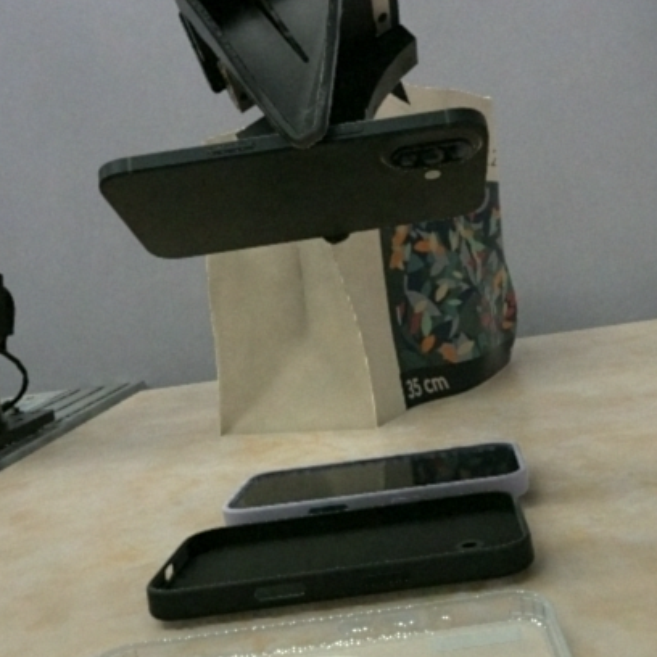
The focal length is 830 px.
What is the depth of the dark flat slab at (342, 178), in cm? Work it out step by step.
Physical size ≈ 14.6 cm
Edges: (116, 213), (487, 157)
Size in the image = √((487 - 116)² + (213 - 157)²) = 375 px
Depth = focal length × physical size / size in the image = 830 × 14.6 / 375 = 32.3 cm
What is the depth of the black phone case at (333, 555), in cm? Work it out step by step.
Physical size ≈ 15.7 cm
Edges: (151, 579), (529, 530)
Size in the image = √((529 - 151)² + (579 - 530)²) = 381 px
Depth = focal length × physical size / size in the image = 830 × 15.7 / 381 = 34.2 cm
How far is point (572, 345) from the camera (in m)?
0.833
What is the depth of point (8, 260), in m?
0.977
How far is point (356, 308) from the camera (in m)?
0.613
